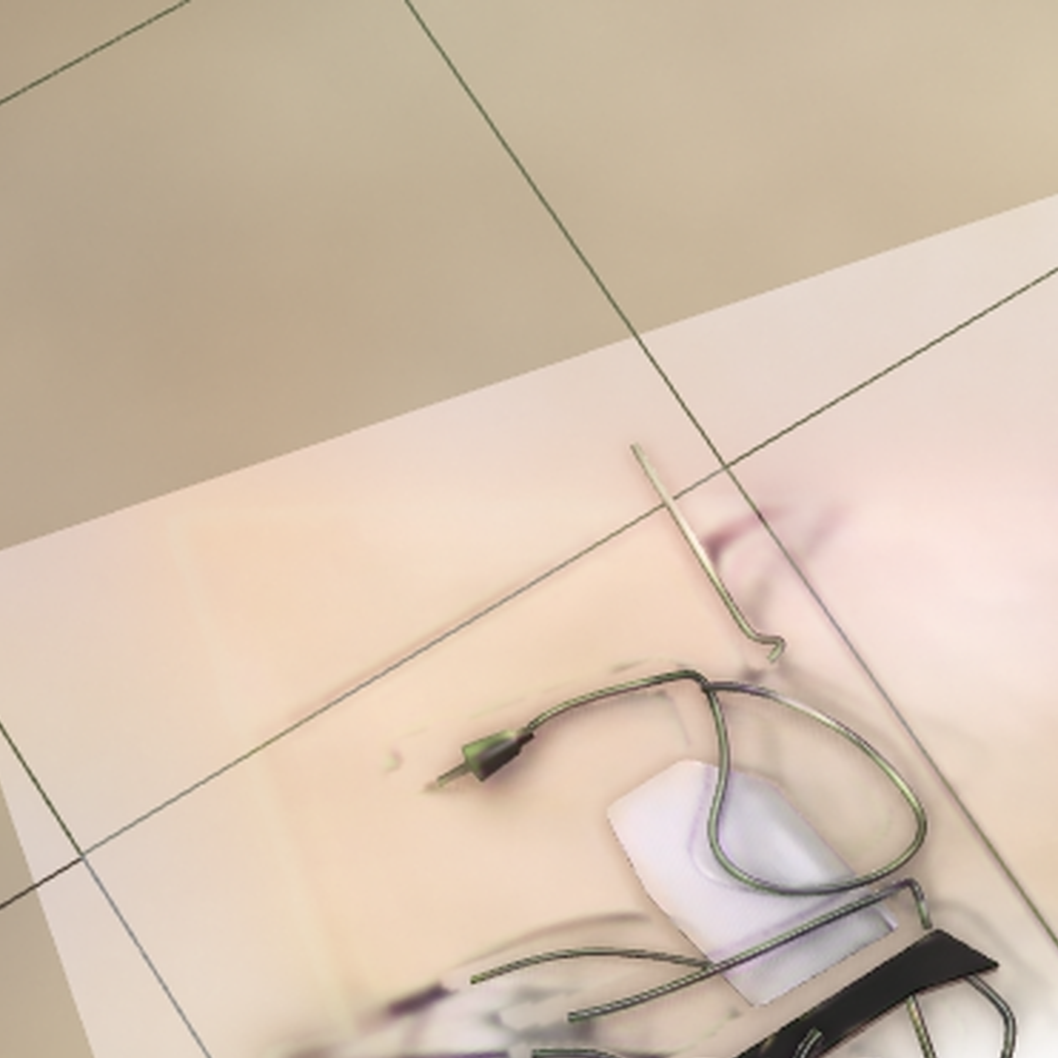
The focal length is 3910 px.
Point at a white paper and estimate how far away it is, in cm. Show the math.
Pixel: (654, 828)
Edge pixels: (626, 795), (795, 929)
Apparent span = sqrt((795 - 626)**2 + (929 - 795)**2) = 216 px
Real span ~ 11.1 cm
Distance = focal length * real span / apparent span = 3910 * 11.1 / 216 = 200.9 cm
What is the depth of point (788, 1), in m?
2.171
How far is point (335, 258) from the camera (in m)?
2.101
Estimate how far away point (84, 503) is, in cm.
204.5
